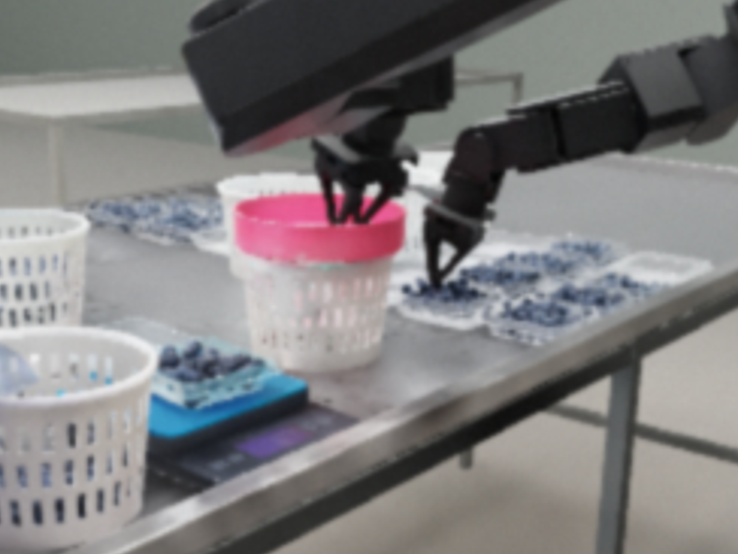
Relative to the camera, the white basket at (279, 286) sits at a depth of 123.1 cm.
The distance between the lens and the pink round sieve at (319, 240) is 120.0 cm.
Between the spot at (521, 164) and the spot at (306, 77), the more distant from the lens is the spot at (521, 164).
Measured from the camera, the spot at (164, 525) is 83.2 cm away.
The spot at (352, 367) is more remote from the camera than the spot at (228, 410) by 24.3 cm.
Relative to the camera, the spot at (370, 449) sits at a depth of 100.5 cm.
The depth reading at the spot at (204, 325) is 142.0 cm.
